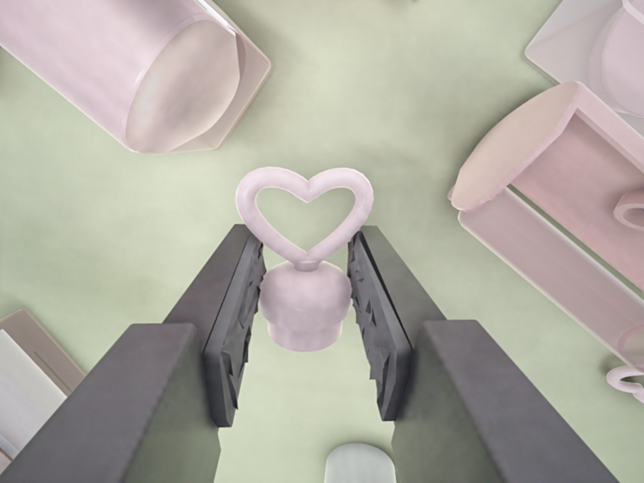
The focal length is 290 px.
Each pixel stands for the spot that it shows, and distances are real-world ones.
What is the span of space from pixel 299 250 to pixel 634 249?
0.139m

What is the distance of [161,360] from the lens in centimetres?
2.8

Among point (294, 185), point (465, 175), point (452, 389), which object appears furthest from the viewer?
point (465, 175)

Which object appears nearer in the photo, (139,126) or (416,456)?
(416,456)

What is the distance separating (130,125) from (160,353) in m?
0.061

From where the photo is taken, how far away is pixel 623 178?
0.320 ft

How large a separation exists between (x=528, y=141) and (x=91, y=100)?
0.357 ft

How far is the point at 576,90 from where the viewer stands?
0.074 metres

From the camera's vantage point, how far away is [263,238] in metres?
0.062

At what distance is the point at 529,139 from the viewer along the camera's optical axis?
79mm

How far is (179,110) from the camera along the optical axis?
0.079 meters

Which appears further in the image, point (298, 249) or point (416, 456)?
point (298, 249)

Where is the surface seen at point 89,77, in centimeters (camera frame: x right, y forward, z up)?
(-4.9, 6.2, 3.5)

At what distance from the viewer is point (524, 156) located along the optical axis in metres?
0.076

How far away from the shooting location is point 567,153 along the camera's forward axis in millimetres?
102

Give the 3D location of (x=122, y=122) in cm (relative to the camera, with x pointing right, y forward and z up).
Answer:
(-4.5, 6.5, 2.7)

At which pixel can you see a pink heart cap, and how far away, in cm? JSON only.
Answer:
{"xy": [299, 306], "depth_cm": 5.9}
